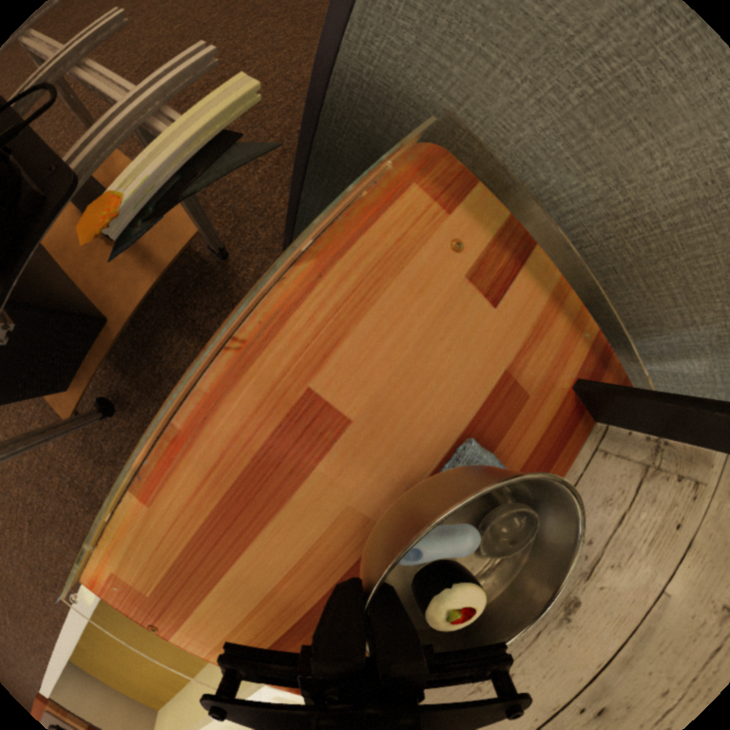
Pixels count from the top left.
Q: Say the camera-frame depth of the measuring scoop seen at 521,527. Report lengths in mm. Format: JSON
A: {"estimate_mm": 157}
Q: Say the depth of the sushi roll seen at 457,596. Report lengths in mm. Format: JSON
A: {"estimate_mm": 126}
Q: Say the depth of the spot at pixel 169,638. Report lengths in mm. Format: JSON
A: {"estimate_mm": 151}
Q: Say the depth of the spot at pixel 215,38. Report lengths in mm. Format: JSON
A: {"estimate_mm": 566}
